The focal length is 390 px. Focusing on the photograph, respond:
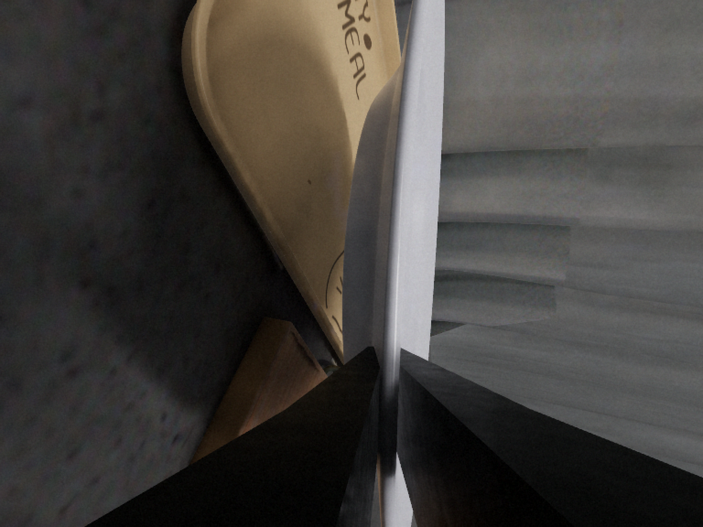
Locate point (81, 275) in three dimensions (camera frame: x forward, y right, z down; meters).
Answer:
(0.114, -0.079, 0.004)

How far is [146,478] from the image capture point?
0.145 m

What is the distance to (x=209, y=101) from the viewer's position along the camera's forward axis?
0.422 ft

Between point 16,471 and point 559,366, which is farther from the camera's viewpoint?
point 559,366

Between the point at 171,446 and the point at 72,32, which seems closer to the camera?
the point at 72,32

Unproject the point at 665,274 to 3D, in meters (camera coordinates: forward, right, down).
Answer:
(0.480, 0.385, 0.014)

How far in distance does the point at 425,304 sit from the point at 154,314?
152mm

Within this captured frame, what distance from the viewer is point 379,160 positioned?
0.307 feet

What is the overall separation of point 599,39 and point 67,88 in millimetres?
388

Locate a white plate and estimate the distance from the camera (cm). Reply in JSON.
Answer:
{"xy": [391, 319], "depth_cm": 6.2}

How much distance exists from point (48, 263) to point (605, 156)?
47.8 centimetres

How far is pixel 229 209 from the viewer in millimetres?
170

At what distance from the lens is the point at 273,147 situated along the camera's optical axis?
0.190 m

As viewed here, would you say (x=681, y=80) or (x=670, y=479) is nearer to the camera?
(x=670, y=479)

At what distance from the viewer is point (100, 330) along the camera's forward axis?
0.398 ft

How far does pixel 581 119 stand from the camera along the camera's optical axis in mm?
372

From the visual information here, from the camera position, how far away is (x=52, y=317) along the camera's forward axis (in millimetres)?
108

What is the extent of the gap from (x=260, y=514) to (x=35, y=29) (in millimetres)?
125
